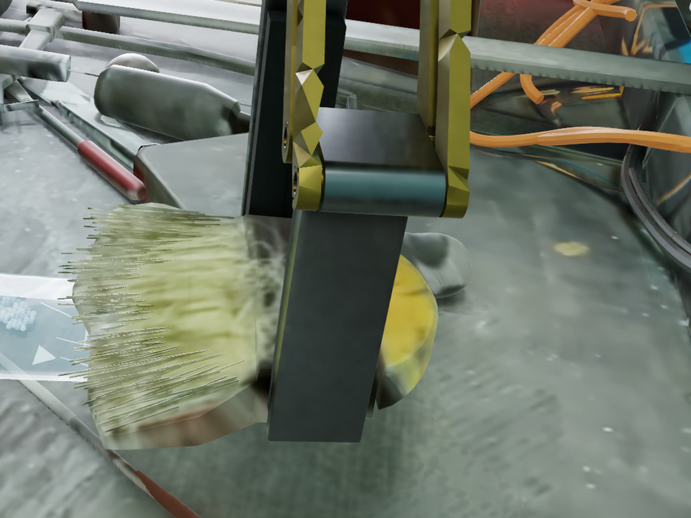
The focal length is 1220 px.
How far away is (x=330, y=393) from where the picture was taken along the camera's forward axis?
271 millimetres

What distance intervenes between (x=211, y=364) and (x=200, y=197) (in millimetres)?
171

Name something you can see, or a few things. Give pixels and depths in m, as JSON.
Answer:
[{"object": "orange cord", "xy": [666, 144], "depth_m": 0.458}, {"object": "red handled file", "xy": [88, 146], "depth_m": 0.489}, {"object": "dark grey cable", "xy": [662, 229], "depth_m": 0.472}, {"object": "brush", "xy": [177, 290], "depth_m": 0.311}, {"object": "thin rod", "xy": [178, 506], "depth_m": 0.334}]

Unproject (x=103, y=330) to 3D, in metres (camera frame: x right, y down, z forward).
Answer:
(-0.061, 0.018, 0.305)

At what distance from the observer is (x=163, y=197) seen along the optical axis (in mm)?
455

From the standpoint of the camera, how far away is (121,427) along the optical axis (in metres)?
0.272

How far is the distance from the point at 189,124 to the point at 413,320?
224 mm

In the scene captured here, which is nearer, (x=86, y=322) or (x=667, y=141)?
(x=86, y=322)

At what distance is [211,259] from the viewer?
0.323 metres

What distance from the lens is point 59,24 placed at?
57.3 centimetres

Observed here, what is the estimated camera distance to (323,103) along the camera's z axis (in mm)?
328

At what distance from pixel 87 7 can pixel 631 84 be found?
0.253 m

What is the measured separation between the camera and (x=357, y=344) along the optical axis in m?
0.263

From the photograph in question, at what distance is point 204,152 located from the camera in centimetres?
48.1

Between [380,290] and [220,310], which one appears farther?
[220,310]

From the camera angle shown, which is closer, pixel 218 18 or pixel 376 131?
pixel 376 131

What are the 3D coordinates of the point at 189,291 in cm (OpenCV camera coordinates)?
(-4.0, 0.8, 31.0)

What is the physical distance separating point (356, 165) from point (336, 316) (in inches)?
1.95
